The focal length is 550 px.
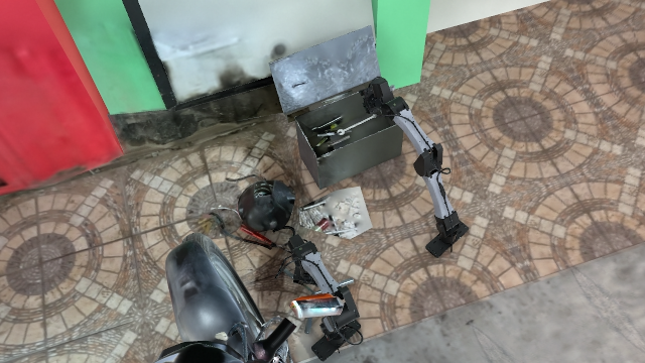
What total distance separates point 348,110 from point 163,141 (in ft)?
2.89

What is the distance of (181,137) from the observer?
264.0 centimetres

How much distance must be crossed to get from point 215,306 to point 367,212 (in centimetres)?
115.4

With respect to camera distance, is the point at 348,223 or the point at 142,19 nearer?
the point at 142,19

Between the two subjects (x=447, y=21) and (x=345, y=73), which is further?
(x=447, y=21)

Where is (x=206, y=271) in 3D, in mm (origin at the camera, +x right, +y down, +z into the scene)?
(-299, 232, 1423)

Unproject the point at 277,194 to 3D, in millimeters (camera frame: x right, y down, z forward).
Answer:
(-189, 53, 2330)

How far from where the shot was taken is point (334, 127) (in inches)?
100.15

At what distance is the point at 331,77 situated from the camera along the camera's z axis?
2355 mm

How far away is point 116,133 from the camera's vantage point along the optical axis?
2.56 meters

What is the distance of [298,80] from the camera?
90.78 inches

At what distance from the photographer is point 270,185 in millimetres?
2396

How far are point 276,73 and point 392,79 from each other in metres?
0.73

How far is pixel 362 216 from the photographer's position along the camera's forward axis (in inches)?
94.09

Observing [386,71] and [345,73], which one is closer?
[345,73]

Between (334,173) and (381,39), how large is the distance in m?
0.65

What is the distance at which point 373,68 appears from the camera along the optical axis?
7.919 ft
